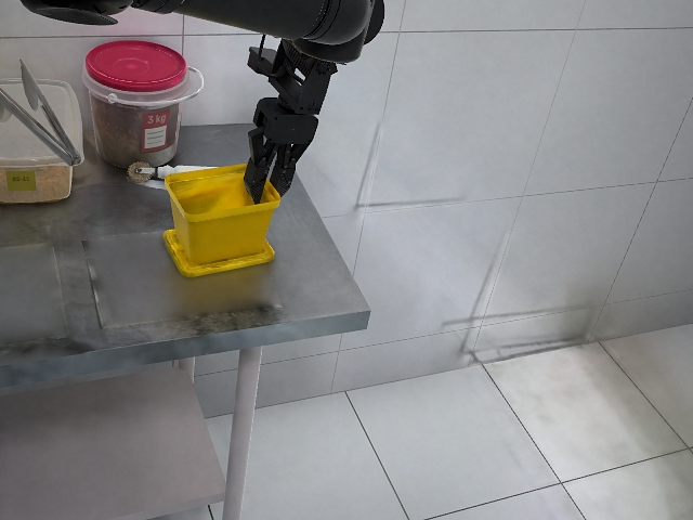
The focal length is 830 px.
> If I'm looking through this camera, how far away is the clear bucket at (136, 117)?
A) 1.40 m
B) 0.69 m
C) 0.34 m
A) 1.40 m
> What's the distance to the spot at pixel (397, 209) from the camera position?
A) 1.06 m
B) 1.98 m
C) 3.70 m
B) 1.98 m
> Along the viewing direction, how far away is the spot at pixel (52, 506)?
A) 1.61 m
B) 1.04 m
A) 1.61 m
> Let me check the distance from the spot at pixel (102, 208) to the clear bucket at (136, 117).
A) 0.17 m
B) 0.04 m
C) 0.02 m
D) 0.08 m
A) 0.17 m
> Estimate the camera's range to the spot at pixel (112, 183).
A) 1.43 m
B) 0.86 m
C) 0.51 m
A) 1.43 m
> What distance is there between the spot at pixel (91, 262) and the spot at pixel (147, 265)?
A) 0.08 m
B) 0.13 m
A) 0.08 m
